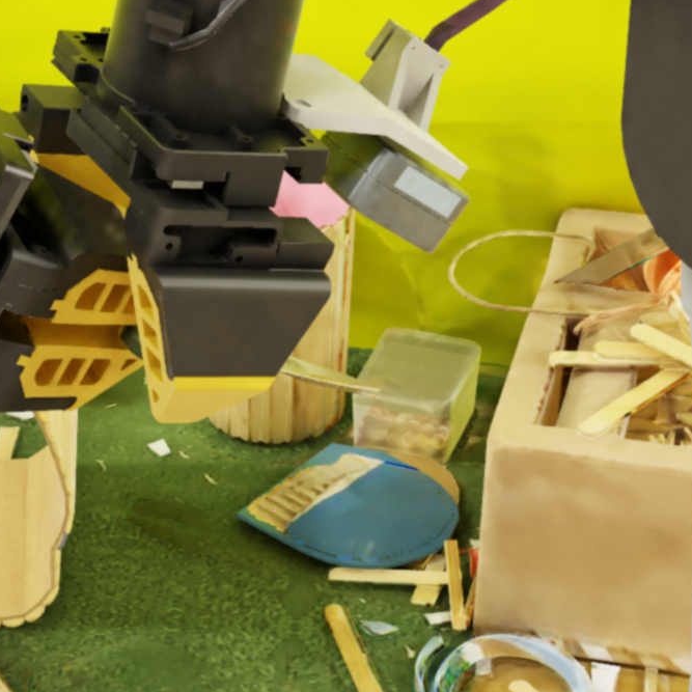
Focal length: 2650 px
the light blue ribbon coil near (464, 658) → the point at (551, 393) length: 113mm
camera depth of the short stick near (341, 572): 1093mm
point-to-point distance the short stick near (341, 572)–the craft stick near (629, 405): 143mm
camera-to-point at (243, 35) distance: 804mm
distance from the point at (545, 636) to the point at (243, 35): 348mm
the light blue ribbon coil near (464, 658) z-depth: 1046mm
